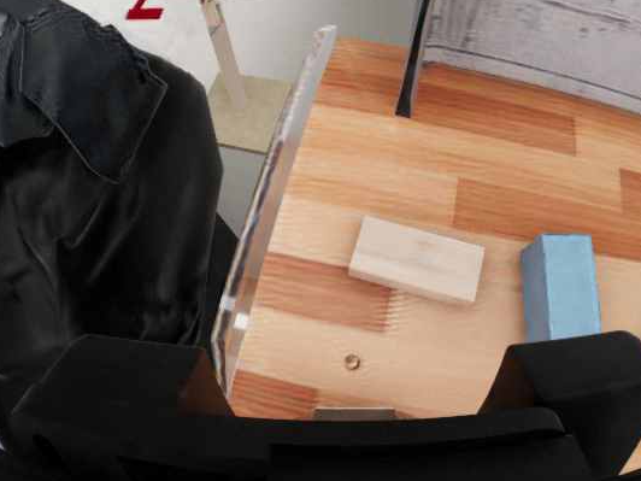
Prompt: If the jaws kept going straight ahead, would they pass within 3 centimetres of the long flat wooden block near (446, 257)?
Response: No

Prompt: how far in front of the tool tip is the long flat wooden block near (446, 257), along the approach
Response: Looks like 6.6 centimetres.

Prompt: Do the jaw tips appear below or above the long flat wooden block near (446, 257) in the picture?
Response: In the picture, the jaw tips are below the long flat wooden block near (446, 257).

